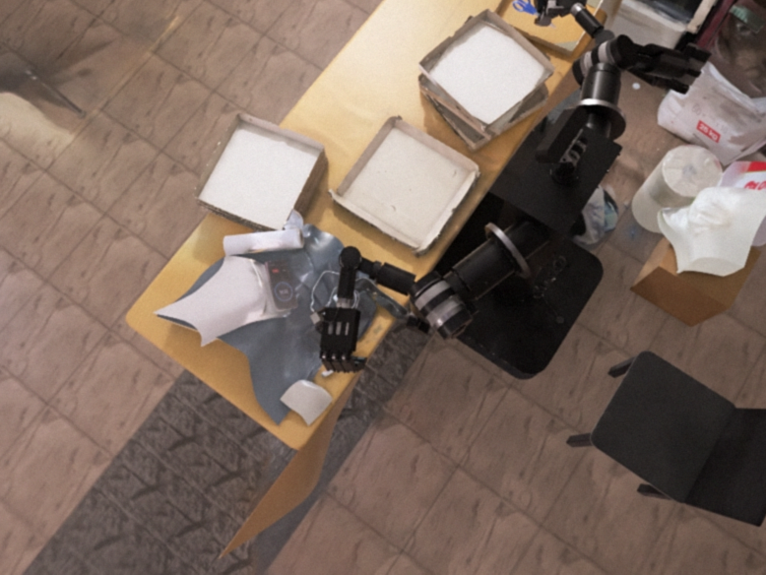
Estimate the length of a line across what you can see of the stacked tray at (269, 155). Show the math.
Real size ≈ 35.7 cm
Edges: (214, 149), (304, 192)
Size in the image = √((304 − 214)² + (192 − 149)²) = 100 px
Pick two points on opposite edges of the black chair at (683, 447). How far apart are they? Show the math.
Real size ≈ 43.5 cm
Edges: (665, 499), (706, 386)
Size in the image = √((706 − 665)² + (499 − 386)²) = 120 px
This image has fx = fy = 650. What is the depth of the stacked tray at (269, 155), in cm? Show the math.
Distance = focal length × real size ÷ size in the image = 650 × 35.7 ÷ 100 = 232.1 cm
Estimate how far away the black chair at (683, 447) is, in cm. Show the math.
Distance = focal length × real size ÷ size in the image = 650 × 43.5 ÷ 120 = 235.6 cm
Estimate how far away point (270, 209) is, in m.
2.213
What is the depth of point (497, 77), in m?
2.287
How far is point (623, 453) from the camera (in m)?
2.340
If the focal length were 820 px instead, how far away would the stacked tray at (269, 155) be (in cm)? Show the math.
Distance = focal length × real size ÷ size in the image = 820 × 35.7 ÷ 100 = 292.7 cm
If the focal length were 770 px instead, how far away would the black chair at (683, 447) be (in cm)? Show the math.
Distance = focal length × real size ÷ size in the image = 770 × 43.5 ÷ 120 = 279.1 cm
